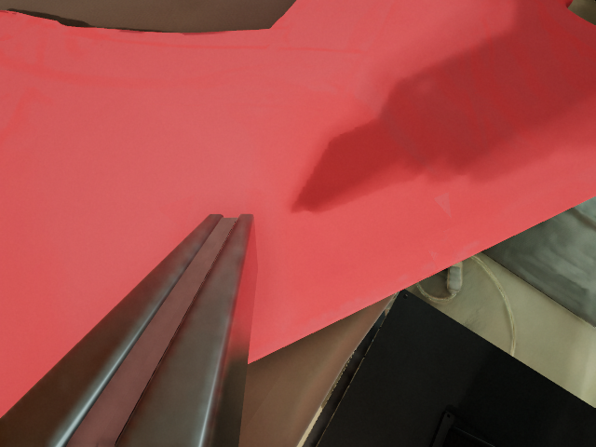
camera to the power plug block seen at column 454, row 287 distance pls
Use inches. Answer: 39.2 inches from the camera.
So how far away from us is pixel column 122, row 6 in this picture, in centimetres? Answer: It's roughly 19.8 centimetres from the lens.
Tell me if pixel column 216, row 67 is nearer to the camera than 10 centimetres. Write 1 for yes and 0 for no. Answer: 0
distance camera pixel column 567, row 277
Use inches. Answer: Somewhere near 40.9 inches.
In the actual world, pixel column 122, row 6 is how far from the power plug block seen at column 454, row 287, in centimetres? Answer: approx 115.2 centimetres
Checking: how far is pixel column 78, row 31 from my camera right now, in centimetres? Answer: Pixel column 78, row 31 sits about 17.3 centimetres away.
